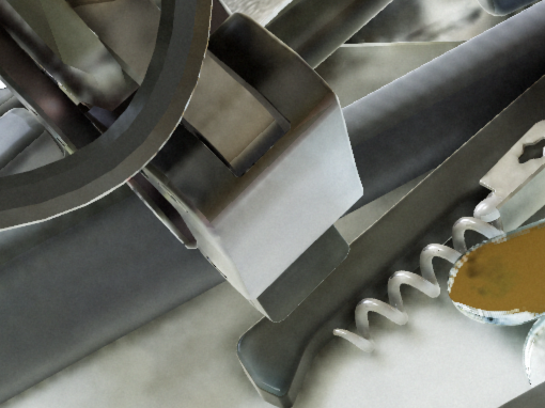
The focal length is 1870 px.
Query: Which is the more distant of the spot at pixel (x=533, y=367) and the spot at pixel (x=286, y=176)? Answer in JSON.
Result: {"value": "spot at pixel (x=533, y=367)"}
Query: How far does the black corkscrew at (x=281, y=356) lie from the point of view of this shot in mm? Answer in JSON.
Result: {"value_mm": 407}
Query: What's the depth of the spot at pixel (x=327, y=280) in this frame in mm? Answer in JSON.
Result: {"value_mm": 416}
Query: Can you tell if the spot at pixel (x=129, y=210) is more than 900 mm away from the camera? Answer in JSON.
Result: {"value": false}
